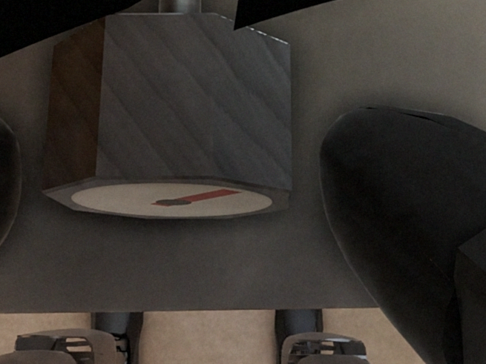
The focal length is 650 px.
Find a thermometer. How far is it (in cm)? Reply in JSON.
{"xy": [199, 137], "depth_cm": 6.0}
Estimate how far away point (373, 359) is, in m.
0.84
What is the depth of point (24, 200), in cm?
9.0
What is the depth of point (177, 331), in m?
0.84
